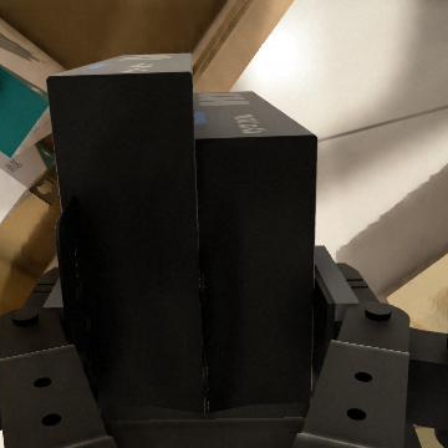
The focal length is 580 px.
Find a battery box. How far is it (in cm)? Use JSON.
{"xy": [248, 352], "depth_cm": 13.4}
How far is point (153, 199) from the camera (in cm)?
12.1
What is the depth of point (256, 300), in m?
0.13
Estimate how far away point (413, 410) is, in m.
0.11
